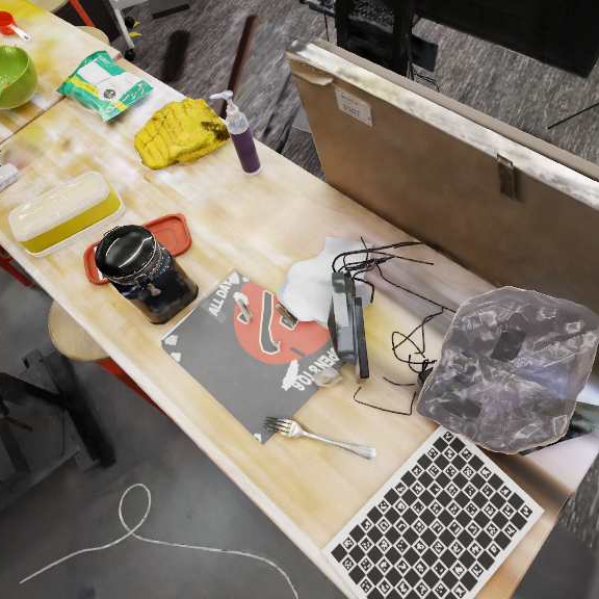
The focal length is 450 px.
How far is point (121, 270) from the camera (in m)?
0.77
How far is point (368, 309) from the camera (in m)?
0.89
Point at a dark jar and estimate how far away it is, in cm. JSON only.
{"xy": [142, 287], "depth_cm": 80.2}
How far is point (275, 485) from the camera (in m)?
0.76
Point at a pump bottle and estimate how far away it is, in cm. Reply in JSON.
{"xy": [246, 142], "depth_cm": 98.0}
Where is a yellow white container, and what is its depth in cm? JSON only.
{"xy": [68, 207], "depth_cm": 98.5}
